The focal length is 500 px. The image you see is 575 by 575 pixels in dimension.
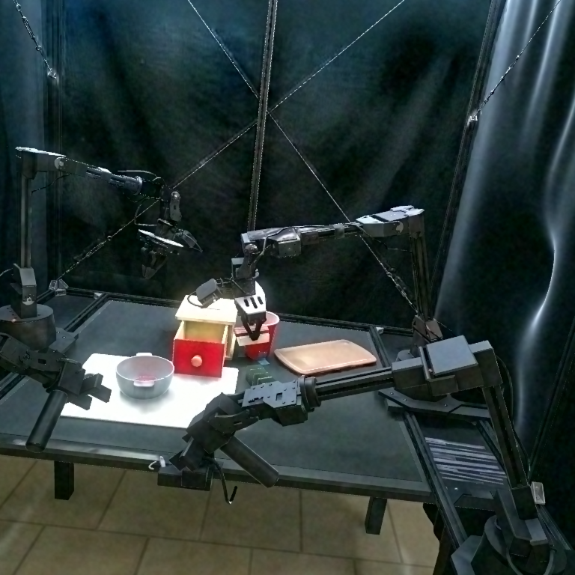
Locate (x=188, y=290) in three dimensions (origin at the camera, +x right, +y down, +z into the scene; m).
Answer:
(-0.318, 0.008, 1.590)

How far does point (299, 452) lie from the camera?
94.3cm

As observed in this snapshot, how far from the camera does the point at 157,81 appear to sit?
1408 mm

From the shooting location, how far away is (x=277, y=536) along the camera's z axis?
172.5 cm

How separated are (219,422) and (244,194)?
3.134ft

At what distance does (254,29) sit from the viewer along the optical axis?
1366 mm

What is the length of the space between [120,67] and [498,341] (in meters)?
1.256

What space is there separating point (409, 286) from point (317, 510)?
936 mm

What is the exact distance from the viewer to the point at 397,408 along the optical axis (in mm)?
1103

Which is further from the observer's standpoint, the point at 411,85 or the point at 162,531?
the point at 162,531

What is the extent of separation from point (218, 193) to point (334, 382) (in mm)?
988

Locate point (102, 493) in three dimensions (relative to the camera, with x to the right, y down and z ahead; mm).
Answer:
(-677, 753, 1817)

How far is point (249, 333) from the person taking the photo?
1.081 meters

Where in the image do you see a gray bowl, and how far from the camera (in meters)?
[153, 368], 1.124 meters

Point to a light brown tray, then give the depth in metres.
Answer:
[338, 350], 1.417 metres

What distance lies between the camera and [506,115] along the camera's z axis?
120.3 centimetres

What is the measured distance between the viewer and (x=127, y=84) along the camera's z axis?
1.411m

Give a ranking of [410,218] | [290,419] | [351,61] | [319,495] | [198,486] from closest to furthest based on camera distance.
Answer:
[290,419] → [198,486] → [410,218] → [351,61] → [319,495]

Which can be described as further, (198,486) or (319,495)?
(319,495)
